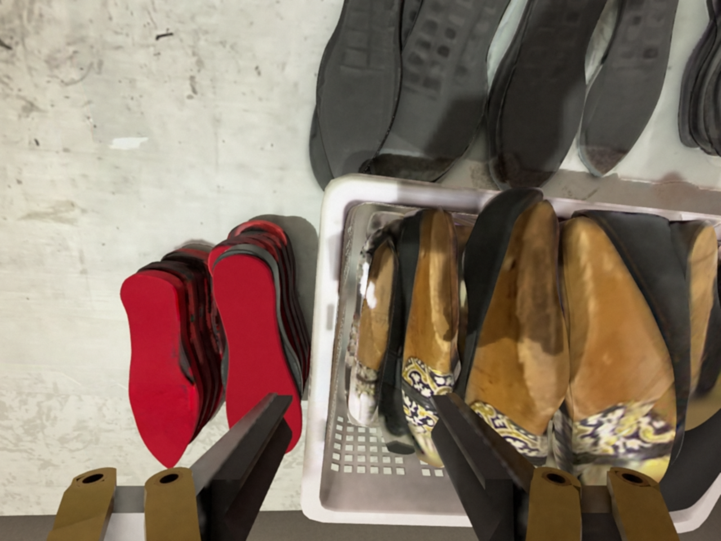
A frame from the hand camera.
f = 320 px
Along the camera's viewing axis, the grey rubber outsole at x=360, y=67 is 305 millimeters out.
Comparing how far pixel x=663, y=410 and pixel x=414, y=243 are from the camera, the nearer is pixel x=663, y=410.
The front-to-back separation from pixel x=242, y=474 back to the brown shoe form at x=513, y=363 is 88 millimeters.
